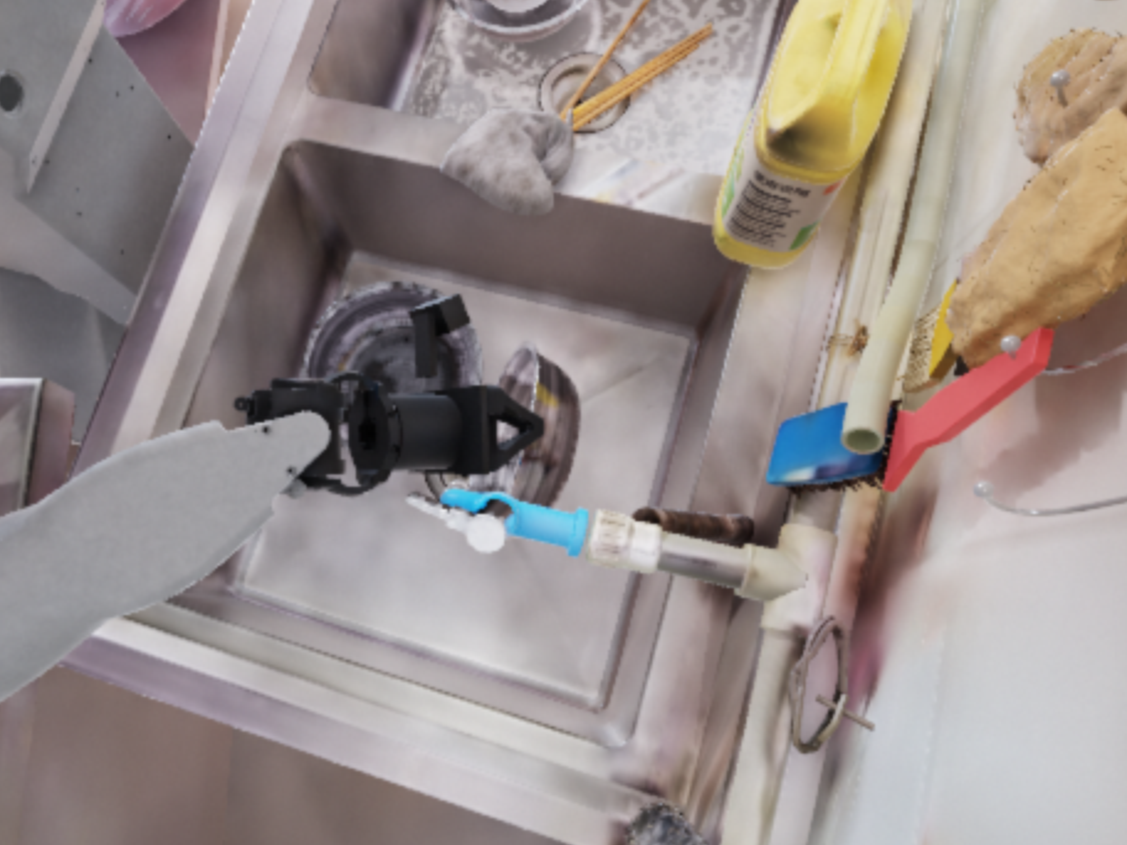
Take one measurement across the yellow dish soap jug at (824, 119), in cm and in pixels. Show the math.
Physical span ≈ 8.7 cm
Endpoints: (758, 91), (872, 139)
Apparent span = sqrt((872 - 758)^2 + (139 - 91)^2) = 124 px
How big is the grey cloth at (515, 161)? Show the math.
Physical span ≈ 11.8 cm
Endpoints: (442, 164), (573, 160)
Apparent span = sqrt((573 - 442)^2 + (164 - 160)^2) = 131 px
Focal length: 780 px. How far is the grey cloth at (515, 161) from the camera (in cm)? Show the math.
Distance from the camera = focal length * physical span / apparent span = 780 * 11.8 / 131 = 70.3 cm
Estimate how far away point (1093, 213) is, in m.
0.272
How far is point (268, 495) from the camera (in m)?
0.484
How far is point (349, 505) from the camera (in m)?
0.906
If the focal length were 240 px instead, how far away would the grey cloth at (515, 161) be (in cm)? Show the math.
Distance from the camera = focal length * physical span / apparent span = 240 * 11.8 / 131 = 21.6 cm
